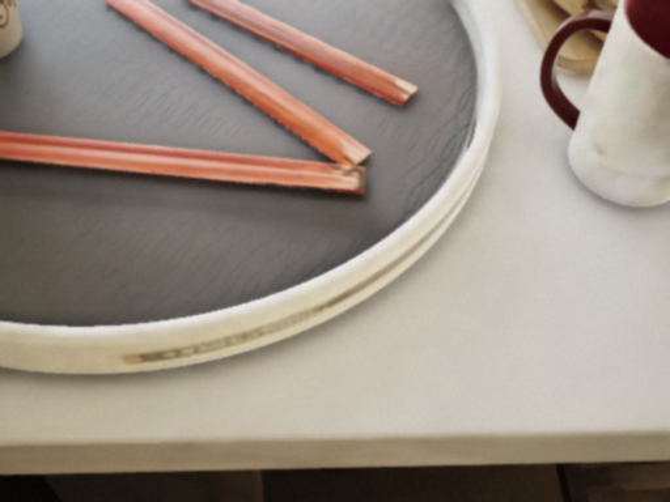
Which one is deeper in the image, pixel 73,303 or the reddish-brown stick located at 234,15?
the reddish-brown stick located at 234,15
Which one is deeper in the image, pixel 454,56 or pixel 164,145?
pixel 454,56
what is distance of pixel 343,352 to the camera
35.8 cm
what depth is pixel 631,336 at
37.2 cm
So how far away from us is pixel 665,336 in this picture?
37.4 cm
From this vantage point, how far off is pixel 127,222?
37.0 cm
